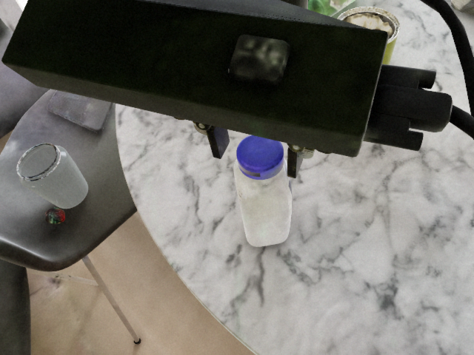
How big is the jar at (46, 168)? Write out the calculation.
True size ≈ 14.7 cm
Endpoints: (23, 154), (87, 193)
Apparent size = √((87 − 23)² + (193 − 154)²) = 75 px
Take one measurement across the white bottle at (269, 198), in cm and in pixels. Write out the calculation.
True size ≈ 4.9 cm
Endpoints: (239, 204), (292, 195)
Apparent size = √((292 − 239)² + (204 − 195)²) = 54 px
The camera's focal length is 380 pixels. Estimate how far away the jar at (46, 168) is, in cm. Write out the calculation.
Depth = focal length × true size / apparent size = 380 × 14.7 / 75 = 74.5 cm
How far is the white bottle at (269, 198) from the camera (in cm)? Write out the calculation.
Depth = focal length × true size / apparent size = 380 × 4.9 / 54 = 34.5 cm
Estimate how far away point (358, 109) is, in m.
0.106
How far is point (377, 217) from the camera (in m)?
0.416
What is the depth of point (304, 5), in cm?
18.8
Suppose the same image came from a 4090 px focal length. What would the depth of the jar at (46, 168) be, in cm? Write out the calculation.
Depth = focal length × true size / apparent size = 4090 × 14.7 / 75 = 801.6 cm
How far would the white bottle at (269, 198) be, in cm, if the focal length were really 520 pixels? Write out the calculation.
Depth = focal length × true size / apparent size = 520 × 4.9 / 54 = 47.2 cm
